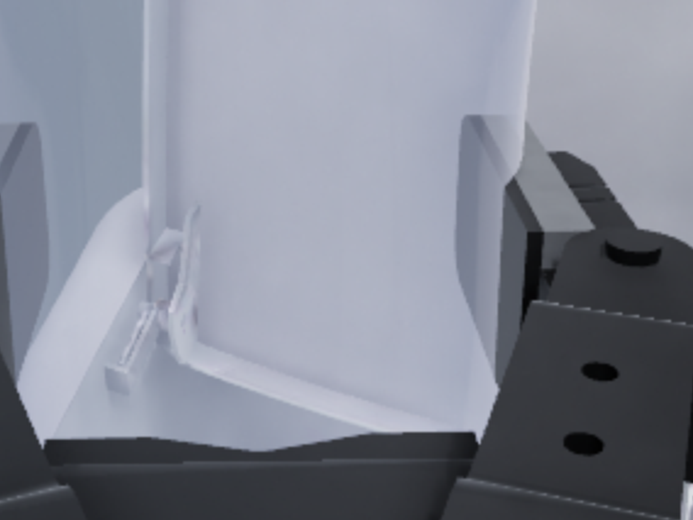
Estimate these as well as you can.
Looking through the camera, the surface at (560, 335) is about 3.6 inches away.
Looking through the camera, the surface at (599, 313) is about 3.8 inches away.
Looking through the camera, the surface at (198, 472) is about 3.4 inches away.
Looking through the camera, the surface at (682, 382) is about 3.4 inches away.
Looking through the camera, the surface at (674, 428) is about 3.2 inches away.
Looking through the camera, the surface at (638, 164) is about 11.7 inches away.
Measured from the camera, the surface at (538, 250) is 4.9 inches away.
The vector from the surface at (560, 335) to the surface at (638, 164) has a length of 8.4 inches.
